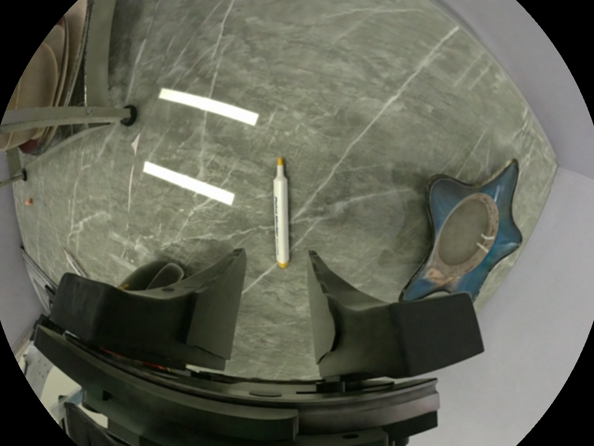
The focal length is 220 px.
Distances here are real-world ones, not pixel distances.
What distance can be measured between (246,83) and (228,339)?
20.1 cm

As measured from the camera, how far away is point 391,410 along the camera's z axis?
0.023 metres

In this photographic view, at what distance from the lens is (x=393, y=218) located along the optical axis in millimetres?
215

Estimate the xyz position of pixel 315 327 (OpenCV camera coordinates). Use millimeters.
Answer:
(10, 54, 102)

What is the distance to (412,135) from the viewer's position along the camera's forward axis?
0.181m

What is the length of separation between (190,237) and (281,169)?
0.426 feet

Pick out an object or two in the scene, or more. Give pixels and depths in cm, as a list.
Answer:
- blue star shaped dish [483,242]: 21.2 cm
- metal dish rack [99,112]: 11.6 cm
- white pen [282,192]: 19.2 cm

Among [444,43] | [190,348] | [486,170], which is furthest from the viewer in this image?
[486,170]

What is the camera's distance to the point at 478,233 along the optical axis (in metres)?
0.215

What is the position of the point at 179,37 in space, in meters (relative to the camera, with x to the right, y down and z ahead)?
(-0.120, -0.190, 0.139)

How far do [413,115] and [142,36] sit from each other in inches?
12.19

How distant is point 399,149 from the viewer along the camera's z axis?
187mm

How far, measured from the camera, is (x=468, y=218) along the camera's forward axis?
206mm

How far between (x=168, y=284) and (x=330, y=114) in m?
0.198

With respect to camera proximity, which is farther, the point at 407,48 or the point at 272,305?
the point at 272,305

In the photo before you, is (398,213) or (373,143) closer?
(373,143)

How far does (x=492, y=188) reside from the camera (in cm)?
17.0

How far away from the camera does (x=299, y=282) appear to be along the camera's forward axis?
246mm
